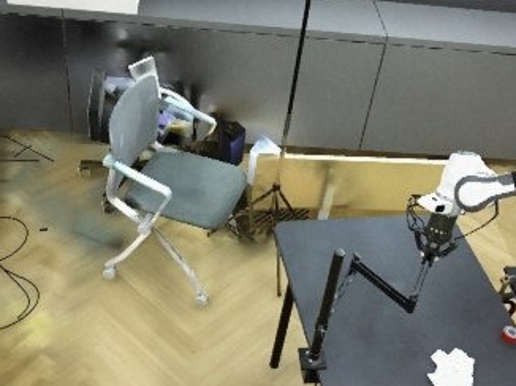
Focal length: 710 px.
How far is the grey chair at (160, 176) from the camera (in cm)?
301.1
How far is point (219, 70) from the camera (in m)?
3.655
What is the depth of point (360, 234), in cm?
251.2
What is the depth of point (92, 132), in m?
3.302
